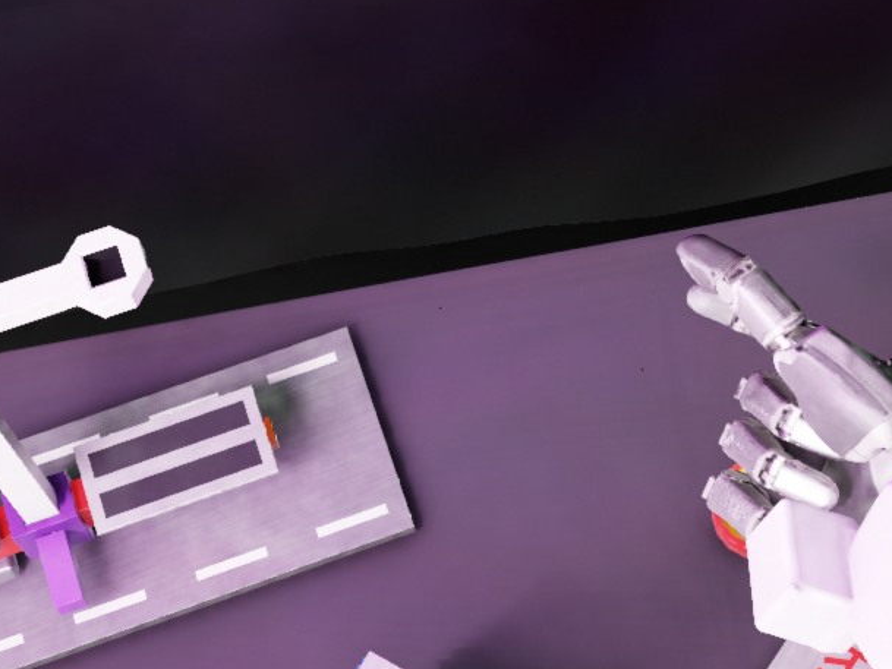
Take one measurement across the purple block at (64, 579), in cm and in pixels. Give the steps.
Actual size ~ 3.8 cm
Endpoints: (51, 533), (73, 610)
Apparent size = sqrt((73 - 51)**2 + (610 - 533)**2) = 80 px
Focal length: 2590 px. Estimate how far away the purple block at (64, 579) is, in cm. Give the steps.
Depth = focal length * actual size / apparent size = 2590 * 3.8 / 80 = 123.0 cm
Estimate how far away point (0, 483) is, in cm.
117.3
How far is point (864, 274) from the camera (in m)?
1.328
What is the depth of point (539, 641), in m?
1.256
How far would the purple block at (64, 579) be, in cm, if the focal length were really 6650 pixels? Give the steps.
Depth = focal length * actual size / apparent size = 6650 * 3.8 / 80 = 315.9 cm
